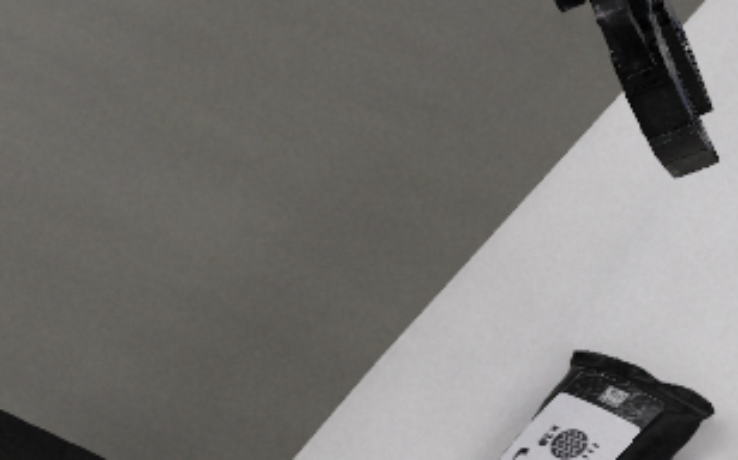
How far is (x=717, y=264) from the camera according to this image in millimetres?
3628

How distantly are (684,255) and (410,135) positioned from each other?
1.12 metres

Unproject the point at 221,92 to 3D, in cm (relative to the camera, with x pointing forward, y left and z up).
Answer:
(478.2, 10.8, 10.1)

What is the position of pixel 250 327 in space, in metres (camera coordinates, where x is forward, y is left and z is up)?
(4.625, 0.084, -0.069)

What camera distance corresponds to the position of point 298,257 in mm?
4667

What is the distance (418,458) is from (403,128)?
4.015 feet

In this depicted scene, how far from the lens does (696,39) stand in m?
3.75

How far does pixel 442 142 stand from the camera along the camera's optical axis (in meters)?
4.74

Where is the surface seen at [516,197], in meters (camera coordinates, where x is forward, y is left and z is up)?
(4.697, -0.106, 0.023)

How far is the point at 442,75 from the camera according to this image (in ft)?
15.69

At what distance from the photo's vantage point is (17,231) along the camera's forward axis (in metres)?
4.70

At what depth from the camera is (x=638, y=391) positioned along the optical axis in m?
3.52

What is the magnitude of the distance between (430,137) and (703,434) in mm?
1218

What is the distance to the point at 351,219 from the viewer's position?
4.69m

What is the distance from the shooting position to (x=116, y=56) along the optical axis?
481.2 cm

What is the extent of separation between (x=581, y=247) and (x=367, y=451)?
188 mm
